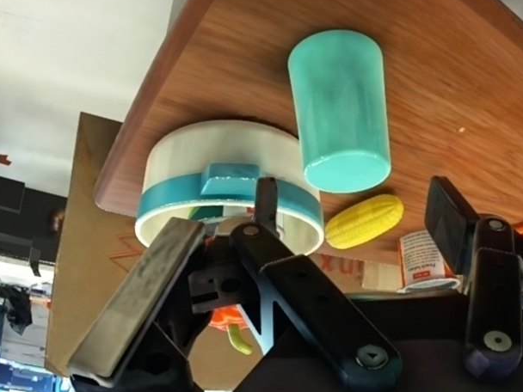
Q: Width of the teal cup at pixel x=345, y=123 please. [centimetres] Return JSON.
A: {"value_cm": 4.1}
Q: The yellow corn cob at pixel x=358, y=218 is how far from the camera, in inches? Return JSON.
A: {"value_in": 14.1}
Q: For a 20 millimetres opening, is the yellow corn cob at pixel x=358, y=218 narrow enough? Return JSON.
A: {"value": false}
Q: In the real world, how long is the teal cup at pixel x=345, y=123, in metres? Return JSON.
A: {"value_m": 0.077}
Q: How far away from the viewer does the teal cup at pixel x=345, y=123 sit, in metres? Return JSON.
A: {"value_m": 0.179}
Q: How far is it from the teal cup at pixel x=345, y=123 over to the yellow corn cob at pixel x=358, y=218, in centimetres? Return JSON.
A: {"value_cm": 19.3}
